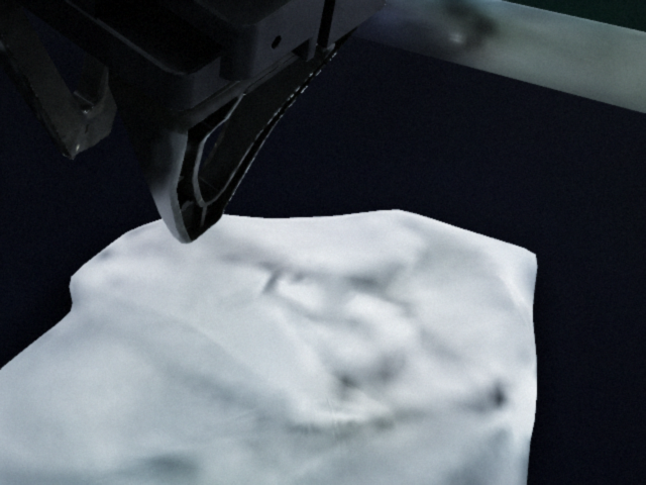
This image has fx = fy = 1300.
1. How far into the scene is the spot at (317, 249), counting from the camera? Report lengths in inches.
13.7 inches
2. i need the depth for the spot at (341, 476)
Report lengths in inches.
12.1 inches
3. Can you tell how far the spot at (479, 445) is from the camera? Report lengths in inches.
12.6 inches
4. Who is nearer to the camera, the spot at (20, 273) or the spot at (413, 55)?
the spot at (20, 273)
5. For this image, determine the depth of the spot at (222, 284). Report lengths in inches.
13.2 inches
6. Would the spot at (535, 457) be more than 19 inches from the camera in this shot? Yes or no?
no
